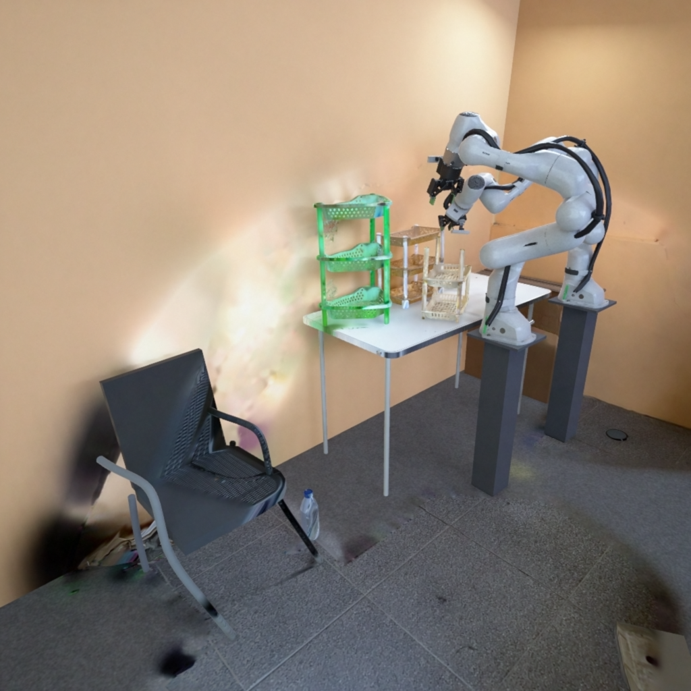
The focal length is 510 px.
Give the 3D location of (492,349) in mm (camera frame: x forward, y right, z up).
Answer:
(2051, 595, -15)

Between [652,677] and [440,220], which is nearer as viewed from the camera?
[652,677]

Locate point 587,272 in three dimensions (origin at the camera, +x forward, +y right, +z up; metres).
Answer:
(2.339, 1.119, 0.339)

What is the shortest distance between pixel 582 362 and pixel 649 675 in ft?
4.524

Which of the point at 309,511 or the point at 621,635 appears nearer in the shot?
the point at 621,635

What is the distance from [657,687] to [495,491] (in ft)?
2.993

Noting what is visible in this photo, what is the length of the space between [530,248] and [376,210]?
61.8 centimetres

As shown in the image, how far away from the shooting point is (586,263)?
7.660 ft

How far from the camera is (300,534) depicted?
188.5cm

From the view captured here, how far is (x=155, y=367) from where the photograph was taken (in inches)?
69.70

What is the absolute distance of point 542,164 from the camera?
1635mm

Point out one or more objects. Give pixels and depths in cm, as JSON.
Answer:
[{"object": "water bottle", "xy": [307, 524], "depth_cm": 201.8}, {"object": "black chair", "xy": [167, 416], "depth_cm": 180.8}, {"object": "green corner rack", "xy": [371, 254], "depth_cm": 235.9}, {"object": "cream shelf rack", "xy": [459, 301], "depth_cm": 217.7}, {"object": "crumpled paper sack", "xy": [123, 551], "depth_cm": 195.6}]

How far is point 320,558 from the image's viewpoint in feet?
6.359

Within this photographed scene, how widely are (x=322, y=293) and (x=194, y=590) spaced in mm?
1202

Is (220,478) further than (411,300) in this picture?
No

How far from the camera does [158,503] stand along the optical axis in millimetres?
1502

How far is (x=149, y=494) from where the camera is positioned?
1500 millimetres

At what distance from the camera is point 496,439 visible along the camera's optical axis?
7.090ft
